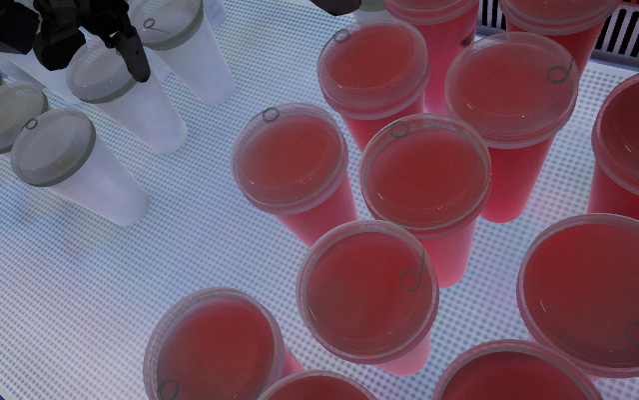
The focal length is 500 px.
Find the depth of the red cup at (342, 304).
Roughly 304 millimeters
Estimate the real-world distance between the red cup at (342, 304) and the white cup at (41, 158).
Roughly 367 millimeters
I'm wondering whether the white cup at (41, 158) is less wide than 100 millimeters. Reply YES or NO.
YES
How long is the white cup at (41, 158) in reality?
Roughly 146 millimeters
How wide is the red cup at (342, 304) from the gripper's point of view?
Roughly 90 millimeters
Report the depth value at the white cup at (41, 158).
Roughly 499 millimeters
